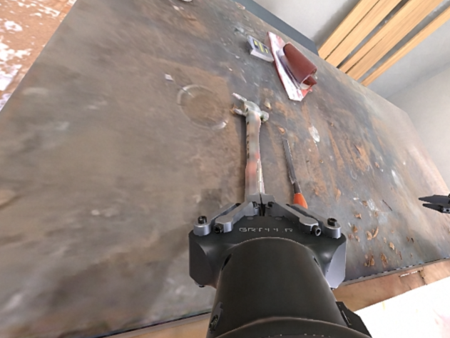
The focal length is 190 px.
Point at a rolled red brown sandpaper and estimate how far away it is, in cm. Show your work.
Position in the image: (306, 73)
Opposite edges: (286, 43), (313, 85)
Apparent size = sqrt((313 - 286)^2 + (85 - 43)^2) = 50 px
True size: about 14.3 cm
Depth = focal length * true size / apparent size = 190 * 14.3 / 50 = 54.3 cm
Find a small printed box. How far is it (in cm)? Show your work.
Position in the image: (252, 43)
Opposite edges: (246, 42), (273, 60)
Apparent size = sqrt((273 - 246)^2 + (60 - 42)^2) = 32 px
True size: about 8.7 cm
Depth = focal length * true size / apparent size = 190 * 8.7 / 32 = 51.7 cm
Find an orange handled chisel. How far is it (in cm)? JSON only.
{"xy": [291, 171], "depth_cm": 38.7}
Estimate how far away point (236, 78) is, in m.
0.43
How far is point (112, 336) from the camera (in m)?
0.17
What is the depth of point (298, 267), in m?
0.07
